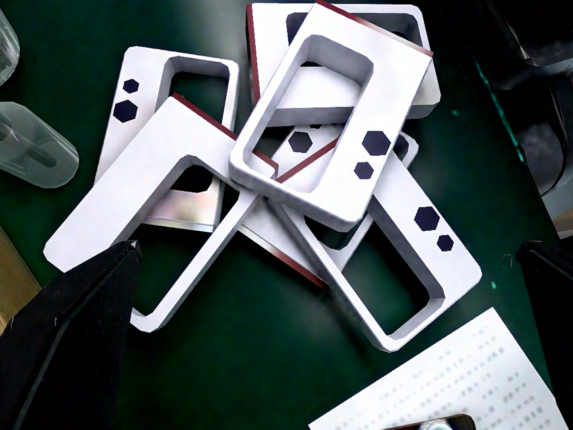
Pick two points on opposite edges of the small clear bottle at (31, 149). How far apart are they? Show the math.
Physical size ≈ 3.1 cm
Endpoints: (19, 177), (44, 122)
Size in the image = √((44 − 19)² + (177 − 122)²) = 60 px
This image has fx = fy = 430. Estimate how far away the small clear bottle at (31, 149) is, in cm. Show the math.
Distance from the camera = focal length × physical size / size in the image = 430 × 3.1 / 60 = 22.2 cm
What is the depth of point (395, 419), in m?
0.231
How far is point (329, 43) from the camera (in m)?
0.213
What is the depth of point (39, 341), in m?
0.059
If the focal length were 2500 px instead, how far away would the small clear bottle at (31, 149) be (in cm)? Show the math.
Distance from the camera = focal length × physical size / size in the image = 2500 × 3.1 / 60 = 129.2 cm
